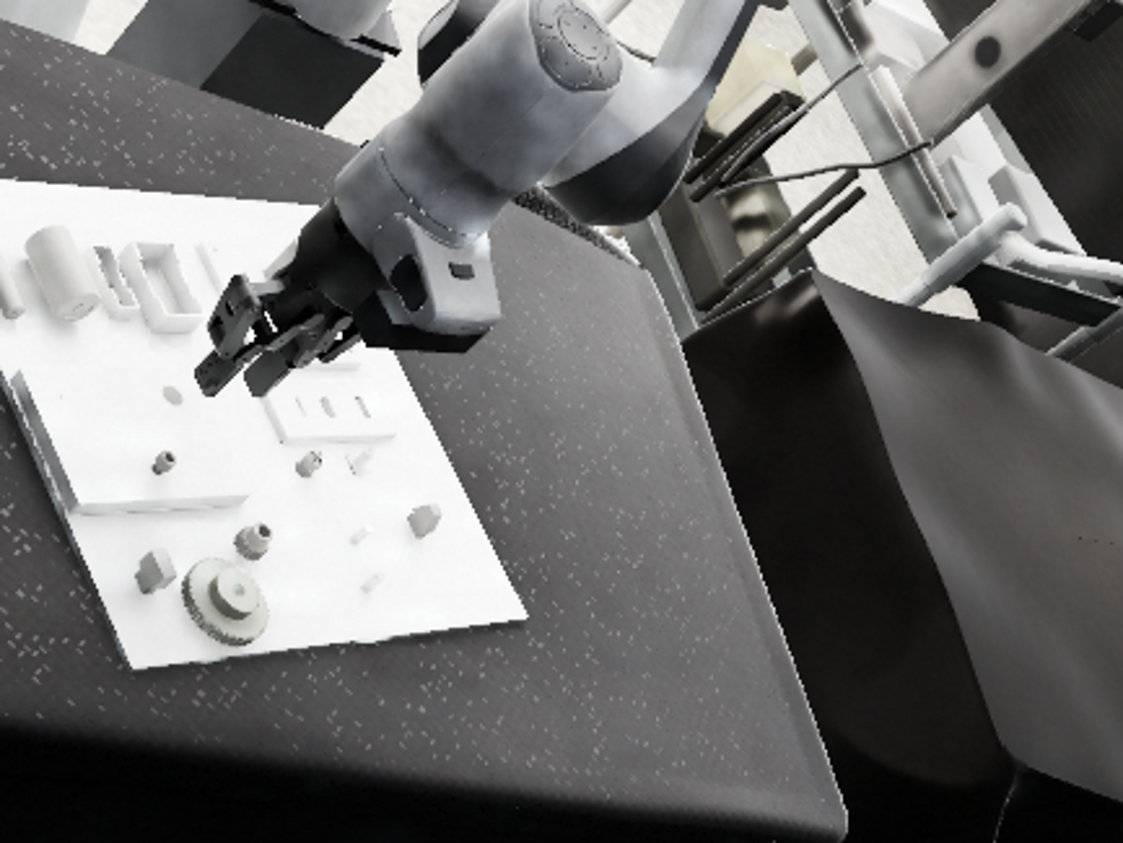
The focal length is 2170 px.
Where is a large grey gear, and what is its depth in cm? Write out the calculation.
Location: (234, 600)
Edge pixels: (192, 568), (259, 635)
Span in the image = sqrt((259 - 192)^2 + (635 - 568)^2) = 95 px
Real span: about 6.1 cm
Depth = focal length * real span / span in the image = 2170 * 6.1 / 95 = 139.3 cm
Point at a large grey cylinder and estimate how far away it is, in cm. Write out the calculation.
Location: (76, 289)
Edge pixels: (39, 228), (84, 318)
Span in the image = sqrt((84 - 39)^2 + (318 - 228)^2) = 101 px
Real span: about 6.7 cm
Depth = focal length * real span / span in the image = 2170 * 6.7 / 101 = 144.0 cm
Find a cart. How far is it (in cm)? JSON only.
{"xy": [1098, 320], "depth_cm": 264.9}
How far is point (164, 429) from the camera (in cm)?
145.5
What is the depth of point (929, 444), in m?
2.22
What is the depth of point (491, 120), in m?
1.23
